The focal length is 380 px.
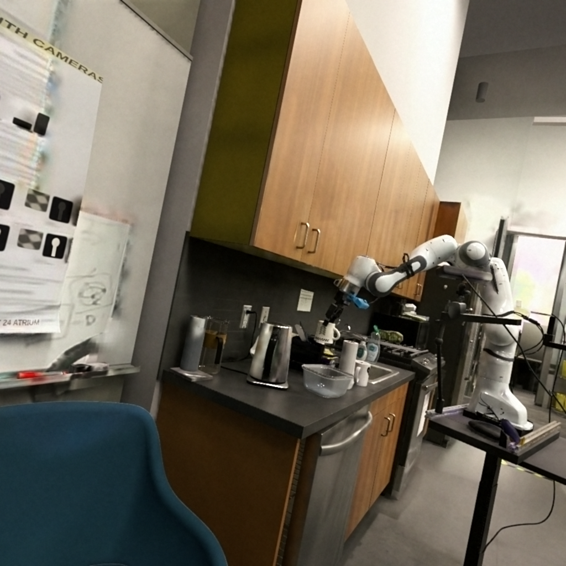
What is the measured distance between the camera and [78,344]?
1.280m

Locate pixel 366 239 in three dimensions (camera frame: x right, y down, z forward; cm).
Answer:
(49.0, -25.7, 222.0)

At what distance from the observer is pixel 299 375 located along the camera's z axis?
5.813ft

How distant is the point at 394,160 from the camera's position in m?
2.410

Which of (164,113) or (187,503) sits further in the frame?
(164,113)

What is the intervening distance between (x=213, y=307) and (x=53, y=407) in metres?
0.680

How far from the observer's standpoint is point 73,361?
50.19 inches

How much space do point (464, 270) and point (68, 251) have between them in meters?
1.228

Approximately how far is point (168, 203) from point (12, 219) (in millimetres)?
550

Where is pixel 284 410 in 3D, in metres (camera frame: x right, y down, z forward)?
(0.006, 0.412, 1.224)

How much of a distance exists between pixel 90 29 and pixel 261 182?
2.217ft

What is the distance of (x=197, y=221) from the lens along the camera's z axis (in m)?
1.409

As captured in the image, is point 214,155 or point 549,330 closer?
point 214,155

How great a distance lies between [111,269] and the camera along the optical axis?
4.388ft

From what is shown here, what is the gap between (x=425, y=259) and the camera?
5.065 ft

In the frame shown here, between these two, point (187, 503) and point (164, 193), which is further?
point (164, 193)

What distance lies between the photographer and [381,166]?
222.3cm
